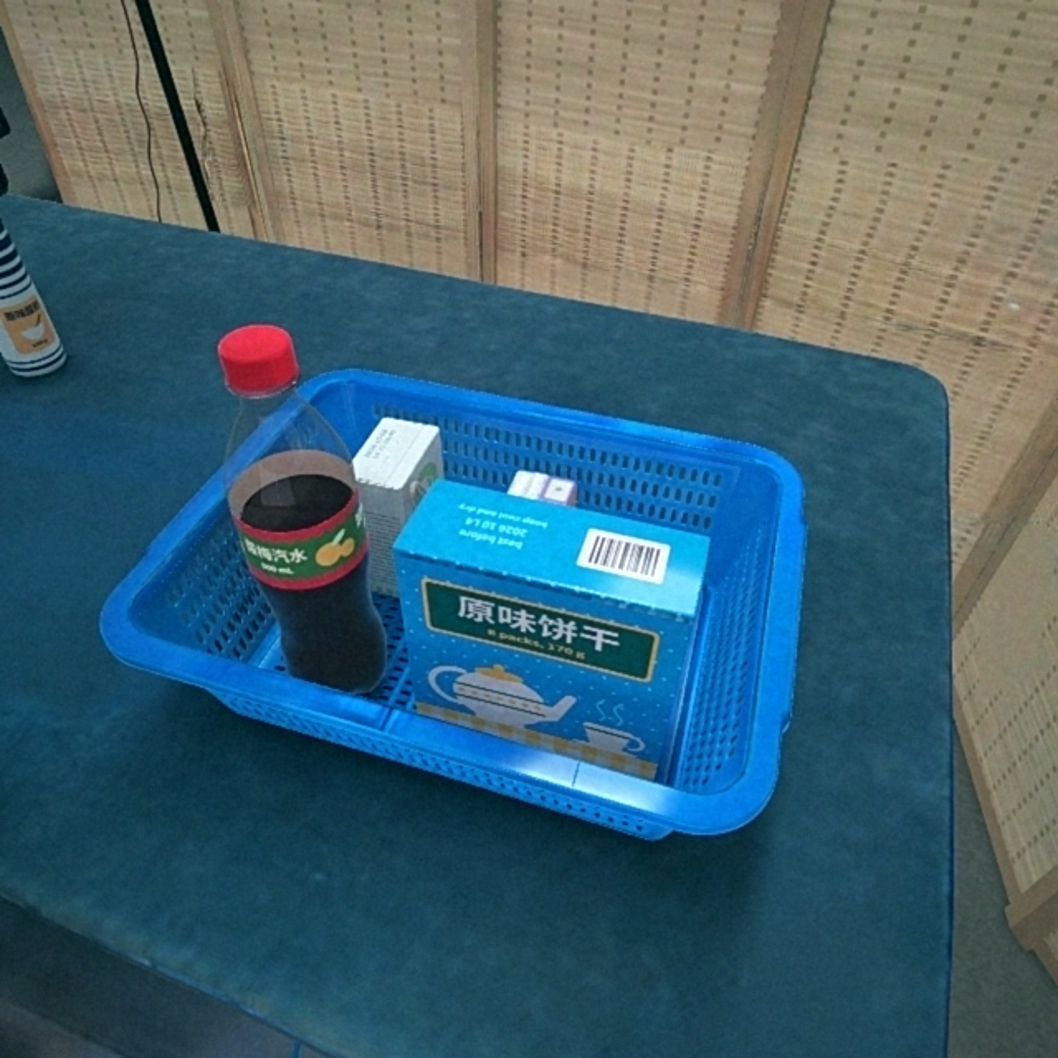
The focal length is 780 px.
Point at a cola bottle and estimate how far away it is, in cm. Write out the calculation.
Pixel: (275, 442)
Edges: (241, 546), (365, 520)
Size in the image = sqrt((365 - 241)^2 + (546 - 520)^2) = 127 px
Physical size: about 6.2 cm
Distance from the camera = focal length * physical size / size in the image = 780 * 6.2 / 127 = 38.1 cm
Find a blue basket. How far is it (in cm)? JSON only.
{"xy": [754, 496], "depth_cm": 50.7}
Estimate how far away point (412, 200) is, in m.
1.514
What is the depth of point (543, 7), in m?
1.201
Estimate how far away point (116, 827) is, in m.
0.432
